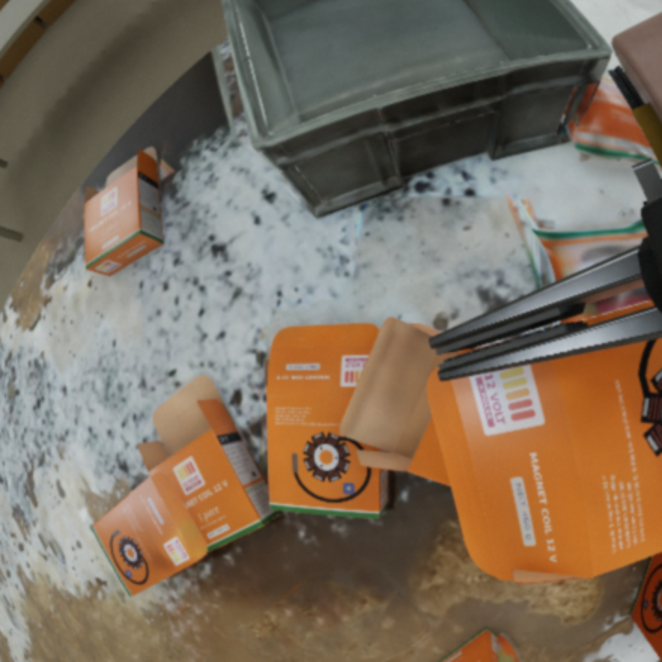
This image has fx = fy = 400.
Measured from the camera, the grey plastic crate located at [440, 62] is 41 centimeters away.
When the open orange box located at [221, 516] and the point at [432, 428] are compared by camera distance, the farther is the open orange box located at [221, 516].
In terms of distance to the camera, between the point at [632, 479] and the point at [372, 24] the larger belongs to the point at [372, 24].
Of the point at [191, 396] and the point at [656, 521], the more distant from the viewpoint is the point at [191, 396].
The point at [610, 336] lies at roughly 9 centimeters from the camera.
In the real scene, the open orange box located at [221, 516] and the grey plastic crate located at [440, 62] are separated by 56 centimeters, point to point.
